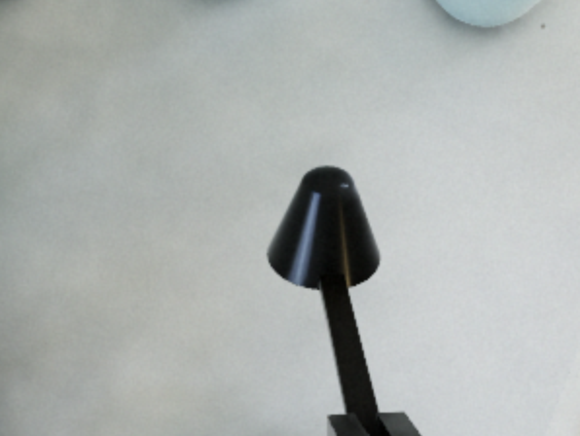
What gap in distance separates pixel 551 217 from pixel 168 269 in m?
0.194

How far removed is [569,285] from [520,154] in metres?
0.070

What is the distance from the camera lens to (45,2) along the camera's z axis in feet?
1.214

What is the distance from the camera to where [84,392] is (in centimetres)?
33.2

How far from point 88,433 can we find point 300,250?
184mm

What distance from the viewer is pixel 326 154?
363 mm

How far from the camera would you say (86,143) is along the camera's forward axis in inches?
14.05

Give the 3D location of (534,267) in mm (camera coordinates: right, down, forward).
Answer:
(120, 26, 358)

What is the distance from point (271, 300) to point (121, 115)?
0.123 meters

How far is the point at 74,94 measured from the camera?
36.1 cm

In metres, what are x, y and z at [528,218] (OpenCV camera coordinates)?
(0.118, 0.002, 0.363)

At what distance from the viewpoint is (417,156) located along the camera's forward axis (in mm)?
366

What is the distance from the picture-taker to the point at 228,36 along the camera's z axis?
37.2 centimetres

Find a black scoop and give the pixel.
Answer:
[316, 224]

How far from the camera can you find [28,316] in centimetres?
33.7
